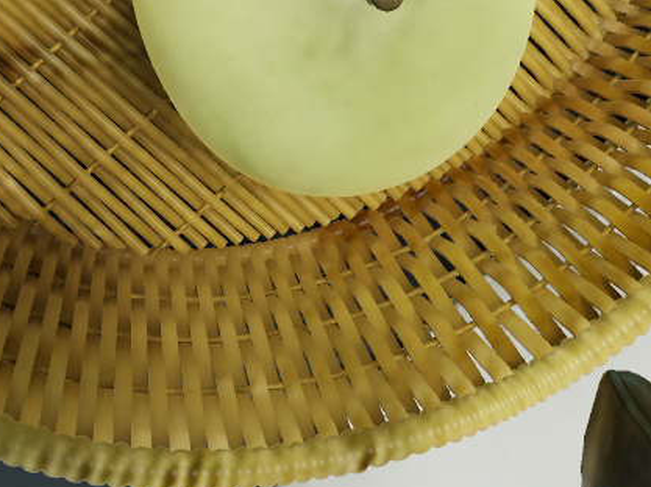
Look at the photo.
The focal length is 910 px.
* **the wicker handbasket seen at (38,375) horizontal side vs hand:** left
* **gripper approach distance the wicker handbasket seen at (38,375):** 0.049 m
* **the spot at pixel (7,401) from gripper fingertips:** 0.070 m
